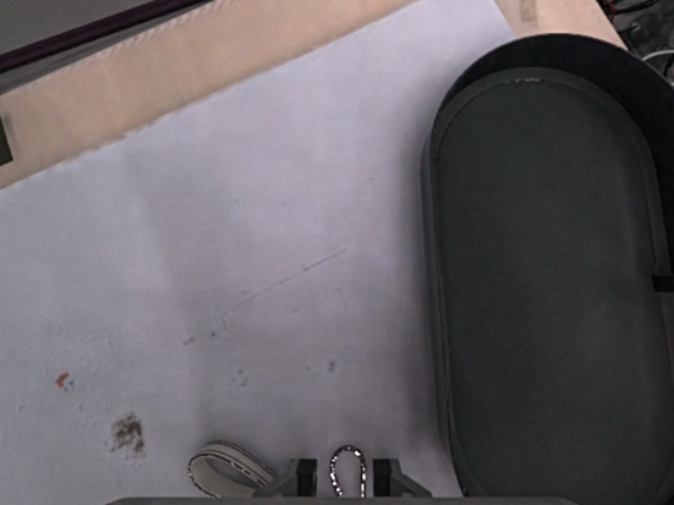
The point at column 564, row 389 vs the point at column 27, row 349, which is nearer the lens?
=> the point at column 564, row 389
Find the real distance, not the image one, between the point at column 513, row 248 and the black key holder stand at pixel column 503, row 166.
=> about 5 cm
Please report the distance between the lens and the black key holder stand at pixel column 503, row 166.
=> about 20 cm
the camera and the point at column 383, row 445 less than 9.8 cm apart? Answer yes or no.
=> no
